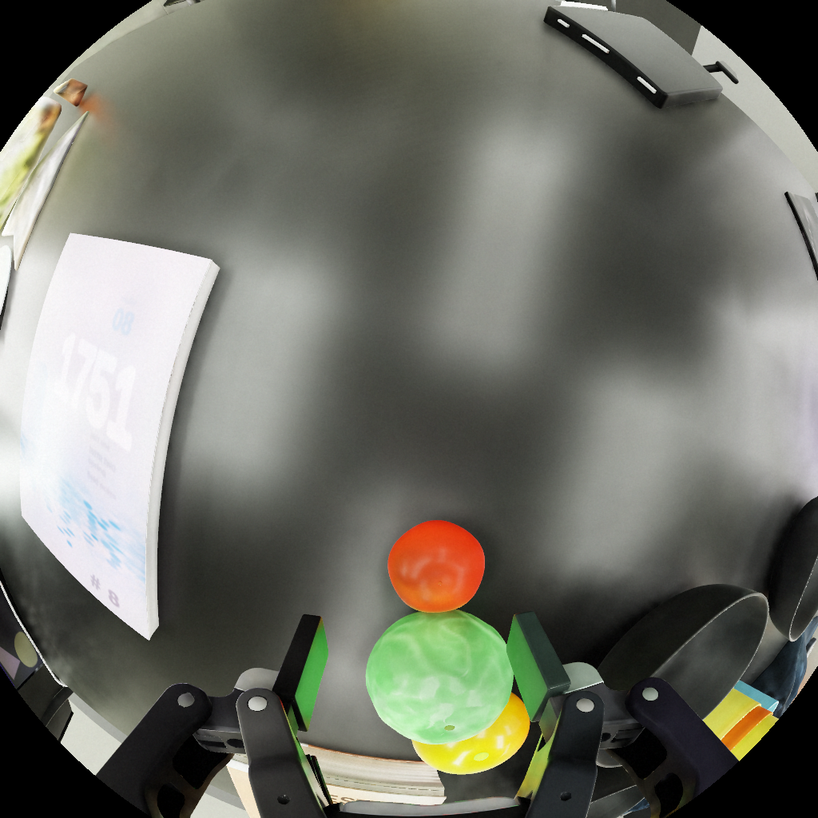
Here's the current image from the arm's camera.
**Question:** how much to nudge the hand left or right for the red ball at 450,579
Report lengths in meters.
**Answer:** 0.015 meters to the right

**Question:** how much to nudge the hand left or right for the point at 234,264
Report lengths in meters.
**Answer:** 0.111 meters to the left

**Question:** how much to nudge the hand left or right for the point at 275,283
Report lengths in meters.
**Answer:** 0.080 meters to the left

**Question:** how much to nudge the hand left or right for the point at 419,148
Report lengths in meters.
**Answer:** 0.004 meters to the right

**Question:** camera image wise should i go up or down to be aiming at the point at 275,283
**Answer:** up

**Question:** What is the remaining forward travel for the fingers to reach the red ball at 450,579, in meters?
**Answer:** about 0.029 meters

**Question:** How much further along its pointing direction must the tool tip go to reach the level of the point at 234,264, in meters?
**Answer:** about 0.084 meters

